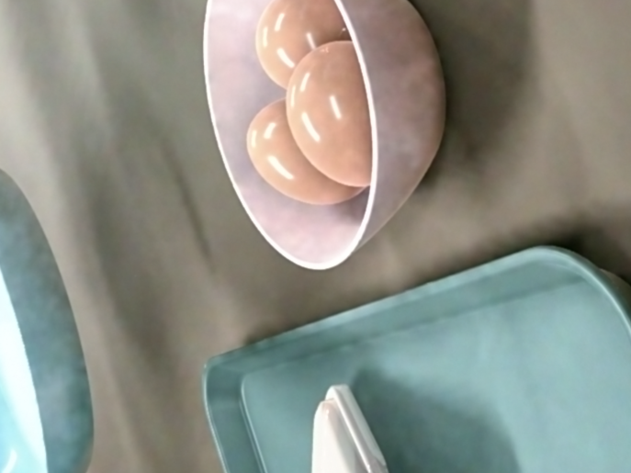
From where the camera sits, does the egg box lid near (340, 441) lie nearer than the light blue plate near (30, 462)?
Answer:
Yep.
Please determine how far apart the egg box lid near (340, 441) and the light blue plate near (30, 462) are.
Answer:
8.2 in.
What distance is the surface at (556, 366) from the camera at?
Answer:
13.8 in.
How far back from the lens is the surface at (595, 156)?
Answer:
12.4 in.
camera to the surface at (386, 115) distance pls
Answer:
13.1 in.
